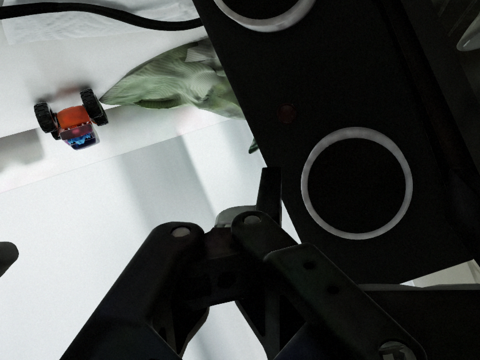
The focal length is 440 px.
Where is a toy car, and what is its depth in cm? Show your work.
Location: (77, 116)
Edge pixels: (43, 131), (105, 113)
Size in the image = √((105 − 43)² + (131 − 113)²) = 65 px
Actual size ≈ 6.2 cm
Distance = focal length × actual size ÷ size in the image = 440 × 6.2 ÷ 65 = 42.0 cm
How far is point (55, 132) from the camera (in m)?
0.424
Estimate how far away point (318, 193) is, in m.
0.167
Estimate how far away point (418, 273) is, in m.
0.186
